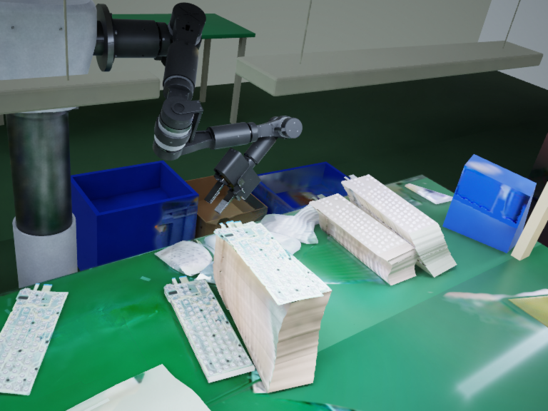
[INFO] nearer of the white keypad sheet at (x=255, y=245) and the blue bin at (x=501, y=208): The white keypad sheet.
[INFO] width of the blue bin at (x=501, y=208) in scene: 0.3 m.
